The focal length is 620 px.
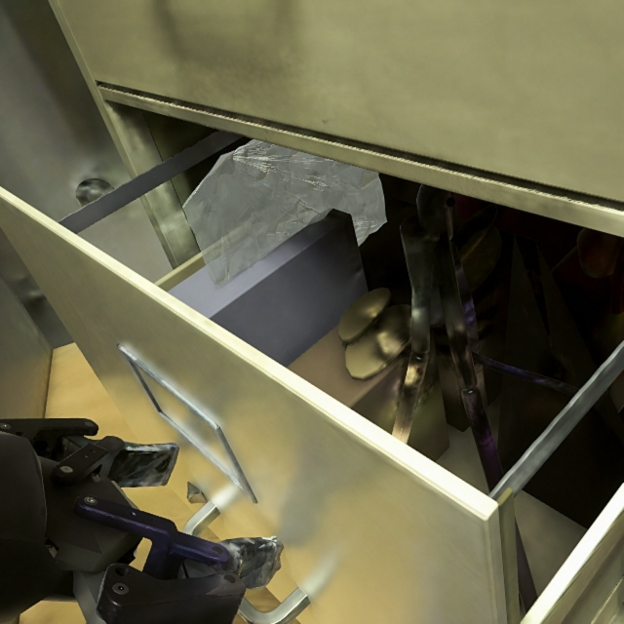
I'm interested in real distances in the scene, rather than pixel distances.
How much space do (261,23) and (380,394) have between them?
0.235 m

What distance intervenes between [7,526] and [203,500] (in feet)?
0.644

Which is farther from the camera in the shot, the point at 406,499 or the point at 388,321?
the point at 388,321

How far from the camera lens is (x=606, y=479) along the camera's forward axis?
0.398 meters

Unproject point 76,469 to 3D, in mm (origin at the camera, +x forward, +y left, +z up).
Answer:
(280, 106, -71)

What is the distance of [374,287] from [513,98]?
0.994 ft

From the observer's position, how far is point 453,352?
31.7cm

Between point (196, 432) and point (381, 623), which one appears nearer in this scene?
point (381, 623)

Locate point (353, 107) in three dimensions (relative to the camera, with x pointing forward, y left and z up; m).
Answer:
(0.224, -0.015, 0.073)

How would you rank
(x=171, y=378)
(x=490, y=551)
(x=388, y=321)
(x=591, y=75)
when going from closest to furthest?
(x=490, y=551)
(x=591, y=75)
(x=171, y=378)
(x=388, y=321)

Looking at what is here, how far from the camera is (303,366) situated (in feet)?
1.350

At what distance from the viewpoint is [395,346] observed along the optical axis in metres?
0.395

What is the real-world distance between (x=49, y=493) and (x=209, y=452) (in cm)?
7.2

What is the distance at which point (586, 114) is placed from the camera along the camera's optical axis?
0.160m

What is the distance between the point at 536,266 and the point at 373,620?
22.4 centimetres

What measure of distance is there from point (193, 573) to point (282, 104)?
0.639 feet

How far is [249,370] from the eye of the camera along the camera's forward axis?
0.584 ft

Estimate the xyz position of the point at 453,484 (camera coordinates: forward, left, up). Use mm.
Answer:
(129, -29, -36)

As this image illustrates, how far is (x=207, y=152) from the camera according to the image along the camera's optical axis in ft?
1.419

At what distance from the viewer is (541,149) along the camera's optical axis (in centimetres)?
17.6

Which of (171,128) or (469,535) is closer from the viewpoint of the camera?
(469,535)

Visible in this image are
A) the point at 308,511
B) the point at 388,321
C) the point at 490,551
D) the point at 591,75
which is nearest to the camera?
the point at 490,551

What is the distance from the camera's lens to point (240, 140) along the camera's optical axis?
0.474 m
